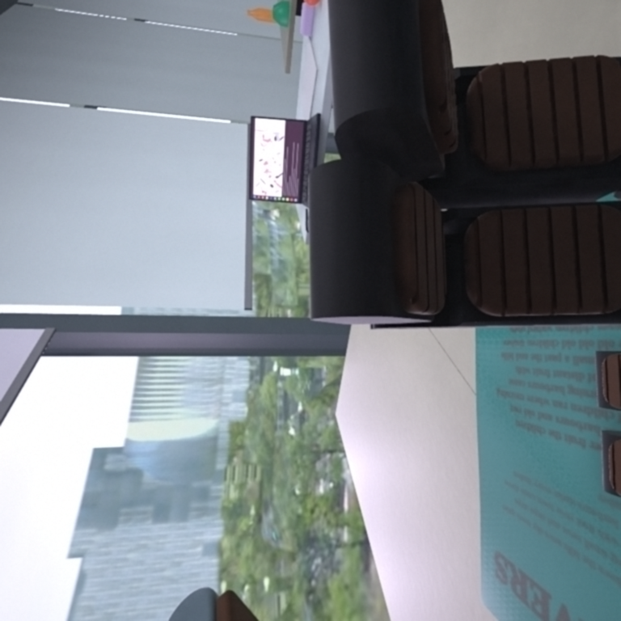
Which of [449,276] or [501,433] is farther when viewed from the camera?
[501,433]

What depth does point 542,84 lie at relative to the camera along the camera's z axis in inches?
2.48

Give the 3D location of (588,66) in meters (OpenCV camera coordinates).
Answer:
(0.045, -0.040, 0.063)

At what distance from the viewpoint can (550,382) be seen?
177mm

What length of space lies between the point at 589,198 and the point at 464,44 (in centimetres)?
36.8

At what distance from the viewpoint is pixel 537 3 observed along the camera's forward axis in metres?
0.27

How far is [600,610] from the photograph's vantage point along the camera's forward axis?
0.15 m

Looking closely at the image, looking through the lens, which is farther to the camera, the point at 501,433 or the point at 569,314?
the point at 501,433

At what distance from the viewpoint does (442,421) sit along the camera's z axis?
1.253 ft

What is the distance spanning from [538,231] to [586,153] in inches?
0.57

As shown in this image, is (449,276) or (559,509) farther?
(559,509)

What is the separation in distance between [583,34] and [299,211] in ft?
4.30

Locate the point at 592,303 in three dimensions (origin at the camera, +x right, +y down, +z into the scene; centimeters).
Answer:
(4.5, -0.1, 6.1)

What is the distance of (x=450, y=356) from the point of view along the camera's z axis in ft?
1.21

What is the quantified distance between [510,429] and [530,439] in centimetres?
1.4

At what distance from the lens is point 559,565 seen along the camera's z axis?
0.555ft

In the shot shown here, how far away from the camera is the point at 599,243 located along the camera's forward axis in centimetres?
6.2
